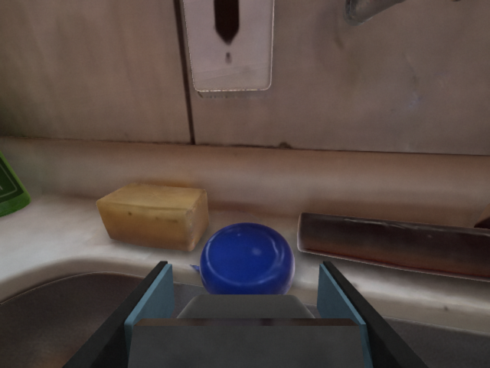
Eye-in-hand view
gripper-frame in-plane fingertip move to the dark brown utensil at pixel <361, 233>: Right 9.2 cm and up 1.4 cm.
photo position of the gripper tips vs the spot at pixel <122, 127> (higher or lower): Lower.
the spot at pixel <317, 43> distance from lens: 17.1 cm.
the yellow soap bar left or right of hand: Left.
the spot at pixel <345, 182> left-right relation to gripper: Right.
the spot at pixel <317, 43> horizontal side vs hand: Right.
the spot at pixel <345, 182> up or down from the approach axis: Up.
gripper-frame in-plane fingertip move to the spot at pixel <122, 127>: Left 15.9 cm and up 11.0 cm.
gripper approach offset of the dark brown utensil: 4.0 cm.
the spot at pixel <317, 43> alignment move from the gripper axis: Right 6.7 cm and up 17.7 cm.
